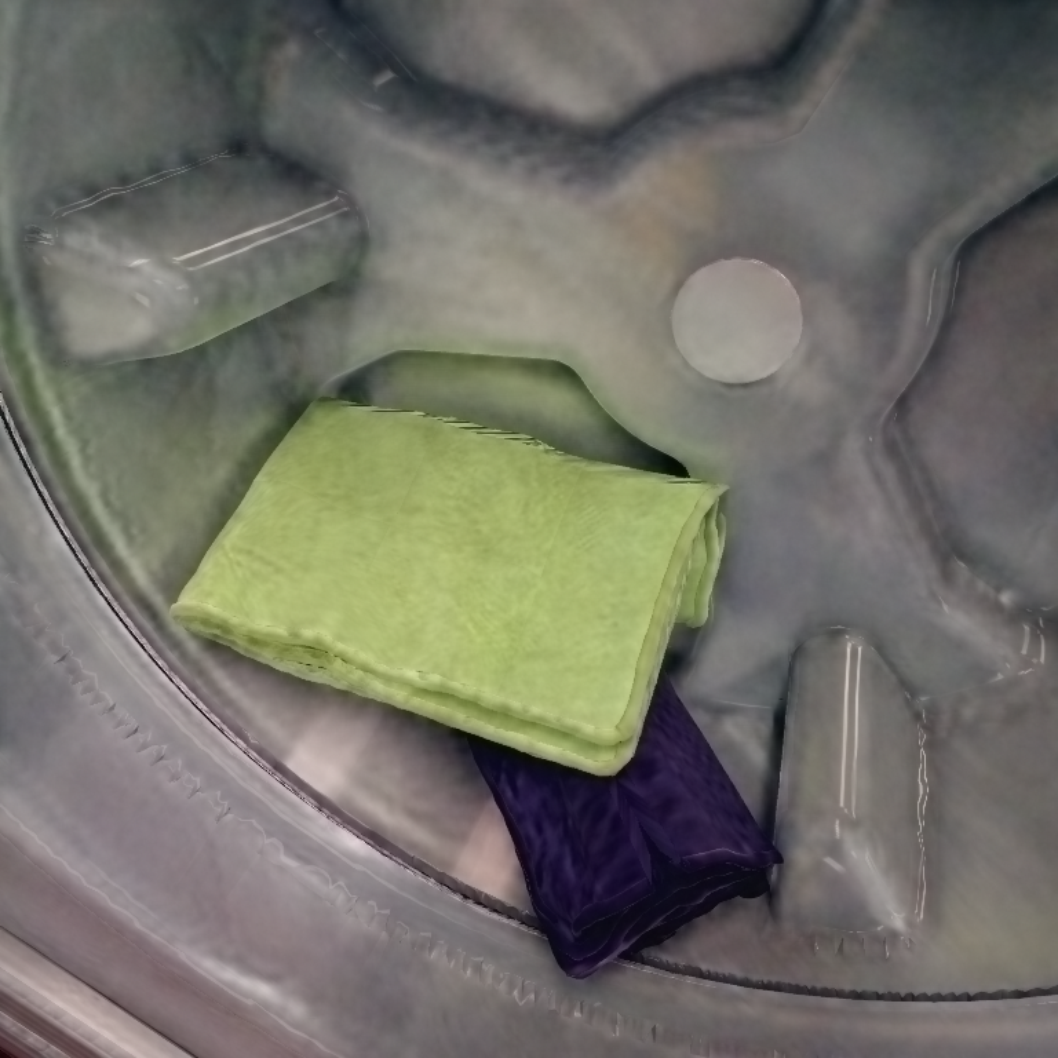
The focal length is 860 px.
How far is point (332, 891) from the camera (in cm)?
19.2
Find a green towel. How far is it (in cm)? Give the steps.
Location: (492, 568)
Edge pixels: (246, 491), (670, 634)
Size in the image = √((670 - 246)² + (634 - 491)²) = 447 px
Physical size ≈ 9.6 cm
Depth = focal length × physical size / size in the image = 860 × 9.6 / 447 = 18.5 cm
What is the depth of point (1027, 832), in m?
0.172
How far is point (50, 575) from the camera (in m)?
0.168
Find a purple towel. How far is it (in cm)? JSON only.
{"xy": [641, 885], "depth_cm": 15.6}
